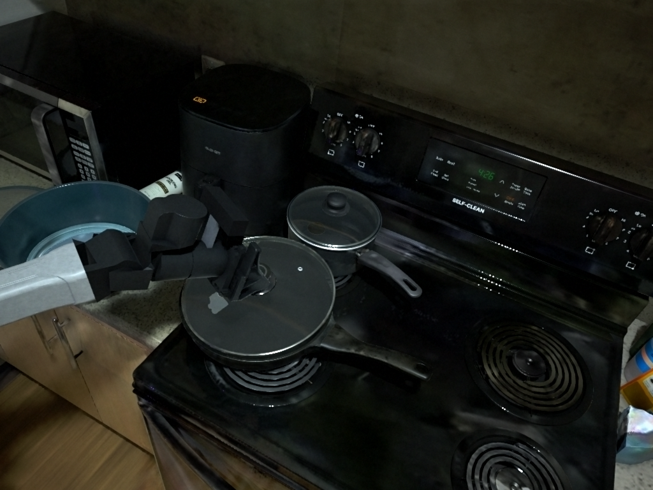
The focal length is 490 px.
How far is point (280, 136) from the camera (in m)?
0.996
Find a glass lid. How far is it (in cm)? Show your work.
Position in the image: (327, 218)
Endpoints: (286, 217), (381, 217)
Apparent span = 381 − 286 = 95 px
Real span ≈ 19.6 cm
Distance = focal length × real span ÷ apparent span = 490 × 19.6 ÷ 95 = 101.1 cm
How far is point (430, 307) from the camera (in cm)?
99.3
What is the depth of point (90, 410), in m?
1.513
